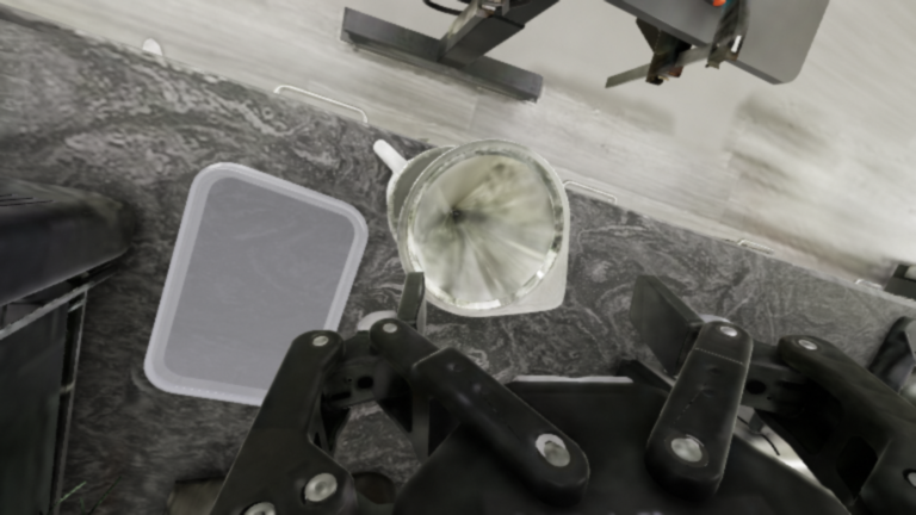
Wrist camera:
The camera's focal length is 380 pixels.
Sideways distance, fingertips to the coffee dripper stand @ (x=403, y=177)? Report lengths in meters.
0.069m to the left.

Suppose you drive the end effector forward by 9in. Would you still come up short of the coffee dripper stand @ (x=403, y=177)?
No.

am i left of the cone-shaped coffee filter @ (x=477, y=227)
No.

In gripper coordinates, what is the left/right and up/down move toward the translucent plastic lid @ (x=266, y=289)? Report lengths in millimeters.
212mm to the left, 98mm down.

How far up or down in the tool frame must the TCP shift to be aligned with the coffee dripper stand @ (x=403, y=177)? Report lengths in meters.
0.017m up.

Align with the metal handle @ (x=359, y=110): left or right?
Left.

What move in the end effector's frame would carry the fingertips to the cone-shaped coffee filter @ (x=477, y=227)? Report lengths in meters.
0.013m to the left, 0.019m down, 0.125m forward.

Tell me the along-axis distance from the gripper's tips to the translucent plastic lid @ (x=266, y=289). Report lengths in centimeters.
17.3cm.

